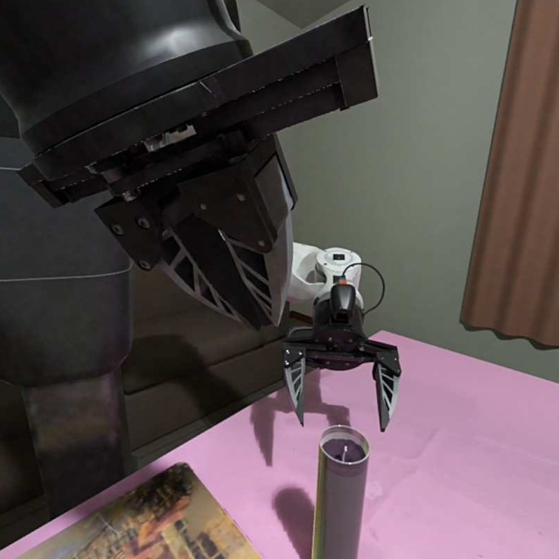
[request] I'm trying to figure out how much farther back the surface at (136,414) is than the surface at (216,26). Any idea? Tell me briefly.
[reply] Taking the surface at (216,26) as the reference, the surface at (136,414) is farther away by 121.4cm.
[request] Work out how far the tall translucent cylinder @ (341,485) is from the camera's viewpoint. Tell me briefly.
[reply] The tall translucent cylinder @ (341,485) has a depth from the camera of 22.2cm.
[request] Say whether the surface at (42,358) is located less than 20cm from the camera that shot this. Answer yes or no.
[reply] no
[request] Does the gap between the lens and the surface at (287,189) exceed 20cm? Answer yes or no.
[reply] no
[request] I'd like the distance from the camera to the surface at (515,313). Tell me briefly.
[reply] The range from the camera to the surface at (515,313) is 158.9cm.
